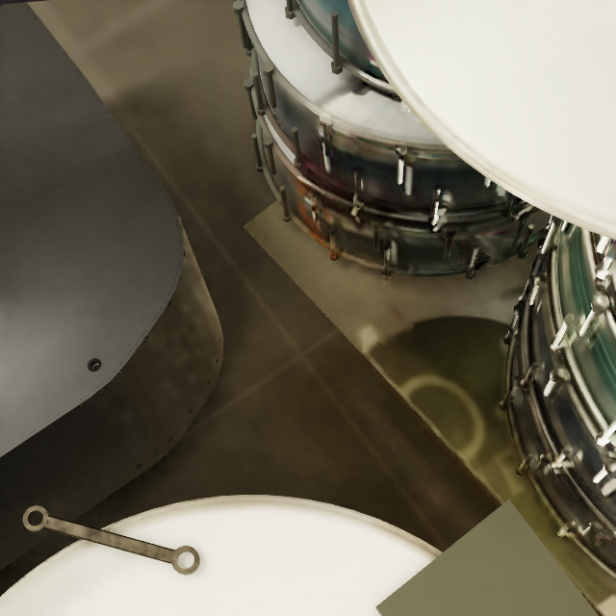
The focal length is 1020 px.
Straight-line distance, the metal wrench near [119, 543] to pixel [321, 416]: 21.5 in.
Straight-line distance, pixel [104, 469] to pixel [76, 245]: 10.2 in.
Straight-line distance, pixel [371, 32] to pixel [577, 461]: 26.1 in.
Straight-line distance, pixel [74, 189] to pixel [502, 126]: 23.9 in.
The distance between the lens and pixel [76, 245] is 38.0 in.
